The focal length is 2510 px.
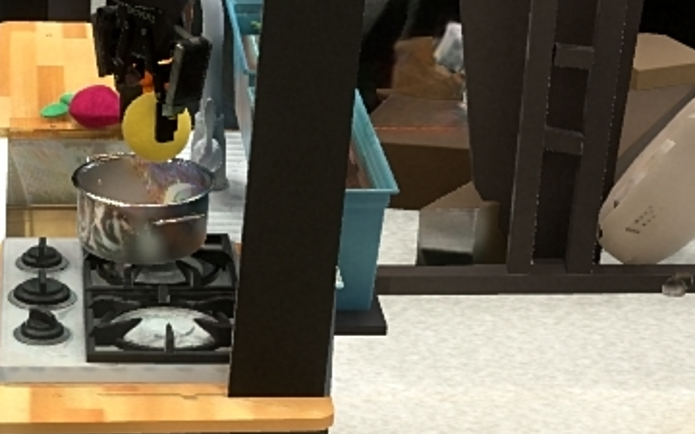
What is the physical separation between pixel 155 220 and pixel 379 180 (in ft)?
0.673

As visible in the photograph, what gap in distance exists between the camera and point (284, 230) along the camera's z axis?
78.94 inches

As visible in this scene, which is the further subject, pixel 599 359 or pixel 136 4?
pixel 599 359

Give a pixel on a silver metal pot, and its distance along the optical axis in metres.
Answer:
(130, 193), 2.310 metres

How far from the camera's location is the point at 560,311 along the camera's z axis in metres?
3.760

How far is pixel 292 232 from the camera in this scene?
2.006 metres

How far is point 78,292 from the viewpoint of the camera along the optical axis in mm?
2206

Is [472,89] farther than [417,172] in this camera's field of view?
No

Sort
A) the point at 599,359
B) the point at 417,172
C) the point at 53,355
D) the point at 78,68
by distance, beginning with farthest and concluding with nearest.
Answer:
the point at 417,172 > the point at 599,359 > the point at 78,68 > the point at 53,355

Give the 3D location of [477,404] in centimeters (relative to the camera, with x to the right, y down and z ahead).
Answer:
(17.8, 25.5, 343.4)

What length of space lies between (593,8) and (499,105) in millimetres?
202

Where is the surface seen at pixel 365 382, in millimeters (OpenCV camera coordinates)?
(25, 230, 3479)

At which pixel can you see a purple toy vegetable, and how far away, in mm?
(95, 107), 2634 mm

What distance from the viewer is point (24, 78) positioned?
2812mm

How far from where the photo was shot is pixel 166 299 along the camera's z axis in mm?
2156

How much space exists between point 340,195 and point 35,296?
0.325 metres

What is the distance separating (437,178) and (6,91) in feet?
4.741

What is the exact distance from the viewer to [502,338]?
3.652m

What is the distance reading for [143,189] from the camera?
2.311 meters
